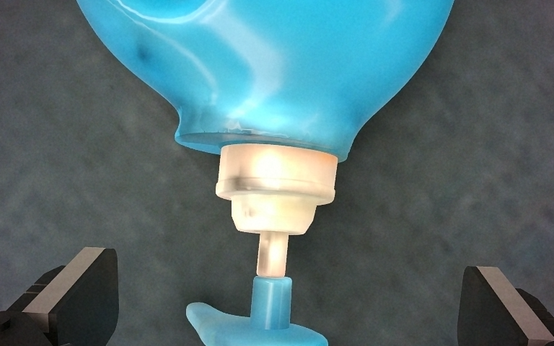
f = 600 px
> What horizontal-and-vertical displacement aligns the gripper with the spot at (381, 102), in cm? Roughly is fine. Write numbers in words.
Right by three centimetres, up by four centimetres
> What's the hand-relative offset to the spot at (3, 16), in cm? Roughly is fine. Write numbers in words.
Left by eleven centimetres, up by seven centimetres, forward by nine centimetres
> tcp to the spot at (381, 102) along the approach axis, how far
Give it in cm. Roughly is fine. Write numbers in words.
Four centimetres
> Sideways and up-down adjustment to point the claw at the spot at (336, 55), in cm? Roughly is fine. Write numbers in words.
Right by one centimetre, up by six centimetres
